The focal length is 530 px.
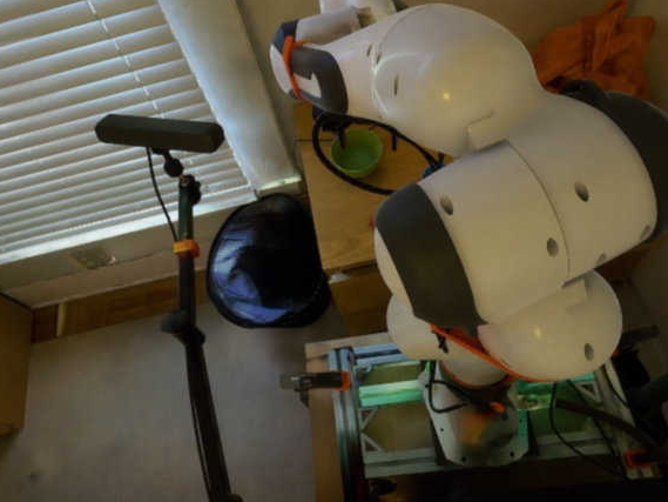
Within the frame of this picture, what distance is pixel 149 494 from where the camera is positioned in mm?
1715

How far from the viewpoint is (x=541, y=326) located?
0.390 meters

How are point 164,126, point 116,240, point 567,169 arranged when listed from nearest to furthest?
point 567,169 → point 164,126 → point 116,240

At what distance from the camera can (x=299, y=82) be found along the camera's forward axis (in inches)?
23.45

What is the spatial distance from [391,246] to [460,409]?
60.1 cm

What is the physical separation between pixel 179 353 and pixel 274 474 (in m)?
0.548

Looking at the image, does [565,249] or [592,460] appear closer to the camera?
[565,249]

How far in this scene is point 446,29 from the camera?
364mm

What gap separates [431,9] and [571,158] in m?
0.164

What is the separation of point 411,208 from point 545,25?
1.199 m

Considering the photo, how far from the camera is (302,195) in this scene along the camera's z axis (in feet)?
5.788

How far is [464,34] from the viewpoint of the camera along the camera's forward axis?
35.3 cm

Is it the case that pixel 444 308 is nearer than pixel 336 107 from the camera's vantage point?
Yes

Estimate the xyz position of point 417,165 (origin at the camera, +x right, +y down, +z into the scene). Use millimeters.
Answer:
(191, -197, 1221)

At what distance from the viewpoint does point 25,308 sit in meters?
2.034

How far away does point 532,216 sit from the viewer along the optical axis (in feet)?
1.074

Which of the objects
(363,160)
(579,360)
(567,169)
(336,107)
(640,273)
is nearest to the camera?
(567,169)

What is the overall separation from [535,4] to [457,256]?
1.160 meters

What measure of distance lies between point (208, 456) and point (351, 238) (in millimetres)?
636

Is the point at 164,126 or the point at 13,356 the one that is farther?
the point at 13,356

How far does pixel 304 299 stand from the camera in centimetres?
148.8

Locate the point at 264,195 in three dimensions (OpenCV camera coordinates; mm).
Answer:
(-217, -173, 1655)

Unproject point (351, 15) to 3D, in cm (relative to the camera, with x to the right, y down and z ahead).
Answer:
(2.1, -28.3, 63.7)
